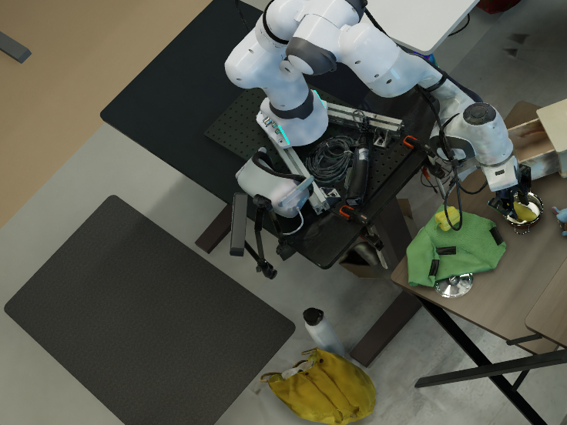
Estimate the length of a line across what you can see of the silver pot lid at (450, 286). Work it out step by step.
Real size ~ 8.9 cm
Endpoints: (435, 289), (472, 284)
Size in pixels = sqrt((472 - 435)**2 + (289 - 284)**2) = 37 px
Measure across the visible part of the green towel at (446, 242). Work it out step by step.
Real size ~ 23.2 cm
Endpoints: (406, 254), (496, 228)
Size in pixels = sqrt((496 - 406)**2 + (254 - 228)**2) = 94 px
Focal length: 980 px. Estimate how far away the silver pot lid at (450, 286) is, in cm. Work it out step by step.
Distance = focal length * real size / size in pixels = 980 * 8.9 / 37 = 235.7 cm
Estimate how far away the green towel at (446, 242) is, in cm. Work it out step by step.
Distance = focal length * real size / size in pixels = 980 * 23.2 / 94 = 241.9 cm
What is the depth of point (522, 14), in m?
3.714
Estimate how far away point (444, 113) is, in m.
2.291
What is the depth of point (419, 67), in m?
2.201
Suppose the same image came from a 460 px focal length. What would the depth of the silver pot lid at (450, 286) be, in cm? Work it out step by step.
Distance = focal length * real size / size in pixels = 460 * 8.9 / 37 = 110.6 cm
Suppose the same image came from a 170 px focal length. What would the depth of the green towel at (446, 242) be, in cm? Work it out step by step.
Distance = focal length * real size / size in pixels = 170 * 23.2 / 94 = 42.0 cm
